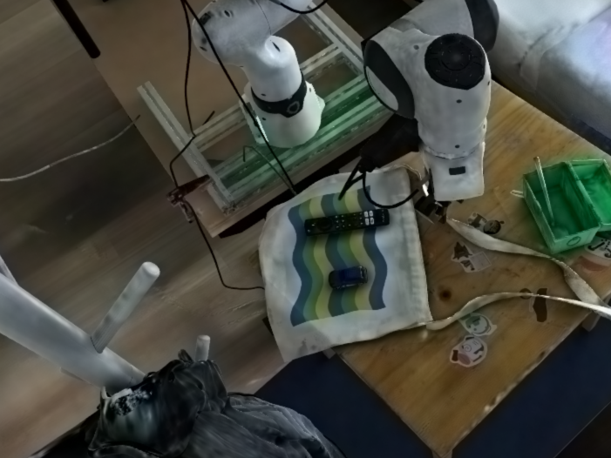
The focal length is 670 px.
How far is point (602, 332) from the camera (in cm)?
159.2
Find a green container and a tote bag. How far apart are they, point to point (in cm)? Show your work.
Green container: at (607, 208), depth ~ 114.5 cm
Tote bag: at (343, 311), depth ~ 115.2 cm
Difference in the image plane ~ 48.5 cm
Depth difference = 115.2 - 114.5 = 0.7 cm
Distance = sqrt(difference in the image plane**2 + depth difference**2) = sqrt(48.5**2 + 0.7**2) = 48.5 cm
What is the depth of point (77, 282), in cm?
244.9
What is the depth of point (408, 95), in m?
0.805
